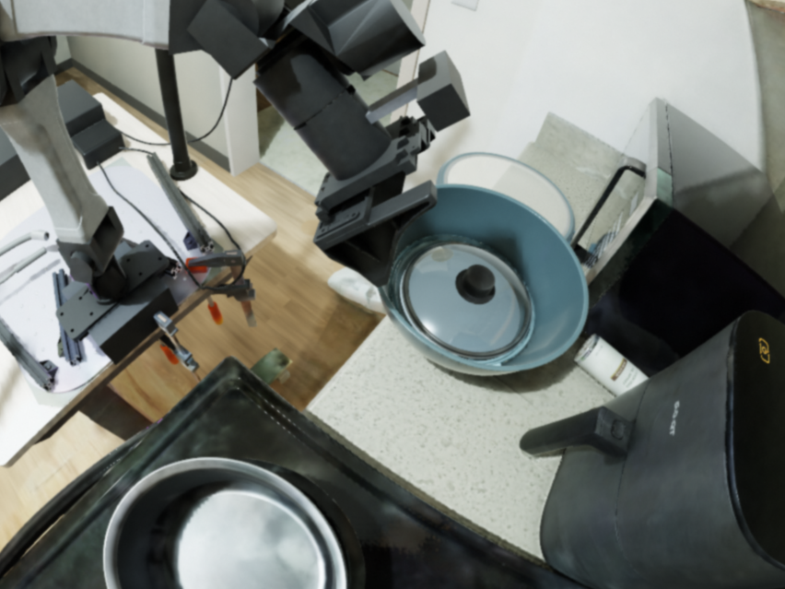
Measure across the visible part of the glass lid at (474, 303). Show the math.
Physical size ≈ 19.2 cm
Edge pixels: (405, 269), (527, 330)
Size in the image = √((527 − 405)² + (330 − 269)²) = 136 px
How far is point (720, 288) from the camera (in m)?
0.368
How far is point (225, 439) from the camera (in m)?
0.372
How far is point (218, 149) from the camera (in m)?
1.927
